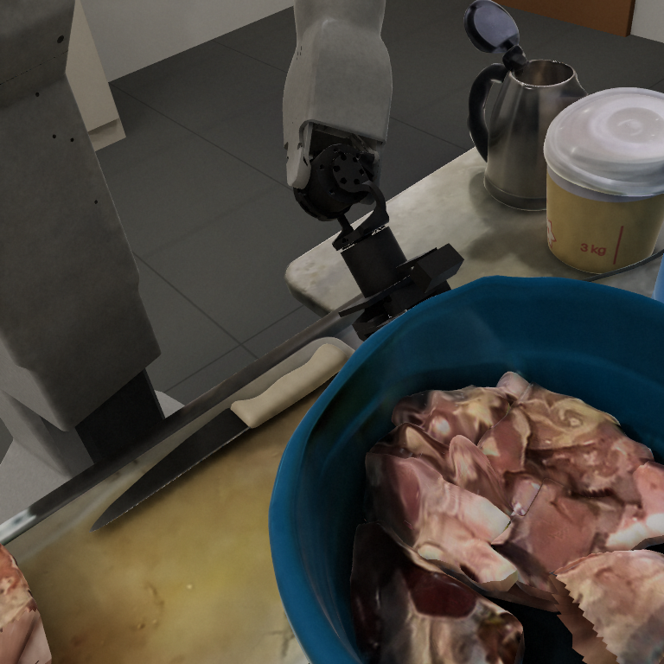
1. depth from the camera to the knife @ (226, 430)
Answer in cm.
about 75.3 cm
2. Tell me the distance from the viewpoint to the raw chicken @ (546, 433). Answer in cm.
about 64.2 cm
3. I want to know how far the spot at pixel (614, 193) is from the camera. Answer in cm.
about 93.4 cm
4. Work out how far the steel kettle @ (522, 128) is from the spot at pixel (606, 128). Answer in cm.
about 17.1 cm
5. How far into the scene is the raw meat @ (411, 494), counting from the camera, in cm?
about 61.5 cm
